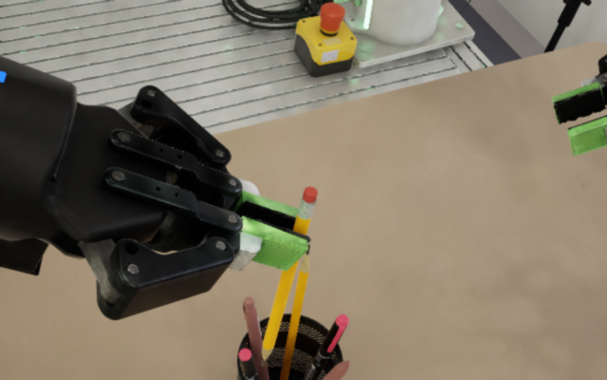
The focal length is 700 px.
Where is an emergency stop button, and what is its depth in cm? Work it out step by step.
Location: (335, 53)
Edge pixels: (295, 53), (351, 31)
Size in pixels = √((351 − 295)² + (53 − 31)²) = 60 px
Real size ≈ 10.0 cm
Distance = focal length × real size / size in pixels = 700 × 10.0 / 60 = 116.7 cm
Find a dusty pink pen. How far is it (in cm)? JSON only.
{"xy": [333, 374], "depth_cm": 51.3}
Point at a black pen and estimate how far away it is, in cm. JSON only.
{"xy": [317, 362], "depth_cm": 56.9}
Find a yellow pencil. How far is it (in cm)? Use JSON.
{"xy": [278, 302], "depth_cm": 39.9}
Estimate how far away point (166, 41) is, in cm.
113.3
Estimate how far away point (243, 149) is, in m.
0.818
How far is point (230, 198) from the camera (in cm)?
36.1
